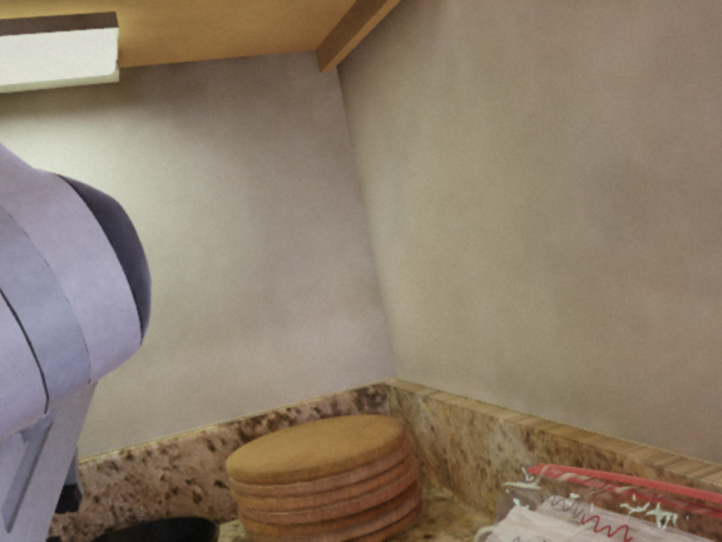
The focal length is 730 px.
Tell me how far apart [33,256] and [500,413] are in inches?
17.14

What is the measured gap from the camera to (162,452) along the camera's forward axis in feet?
2.510

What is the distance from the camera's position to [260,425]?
0.800 metres

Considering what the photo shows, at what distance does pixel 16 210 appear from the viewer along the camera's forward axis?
27.8cm

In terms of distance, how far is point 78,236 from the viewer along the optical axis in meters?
0.282

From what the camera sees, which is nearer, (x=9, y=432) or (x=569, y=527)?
(x=9, y=432)

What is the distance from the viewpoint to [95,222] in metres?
0.289

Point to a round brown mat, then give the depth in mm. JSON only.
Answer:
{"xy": [346, 449], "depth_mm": 669}

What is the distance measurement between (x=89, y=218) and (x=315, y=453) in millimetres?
438

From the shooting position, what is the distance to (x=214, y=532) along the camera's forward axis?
2.202 ft

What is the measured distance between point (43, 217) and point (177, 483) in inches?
21.72

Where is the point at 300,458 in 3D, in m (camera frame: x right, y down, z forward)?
(-0.056, 0.172, 0.670)

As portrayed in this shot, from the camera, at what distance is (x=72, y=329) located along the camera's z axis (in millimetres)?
278

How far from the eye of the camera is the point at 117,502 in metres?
0.749

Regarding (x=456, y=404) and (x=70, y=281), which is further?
(x=456, y=404)

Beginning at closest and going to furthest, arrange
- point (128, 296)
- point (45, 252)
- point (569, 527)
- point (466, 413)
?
point (45, 252) → point (128, 296) → point (569, 527) → point (466, 413)

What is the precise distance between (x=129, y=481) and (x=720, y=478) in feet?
1.882

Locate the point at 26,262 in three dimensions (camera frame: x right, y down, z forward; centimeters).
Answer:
(-12.3, -0.3, 26.9)
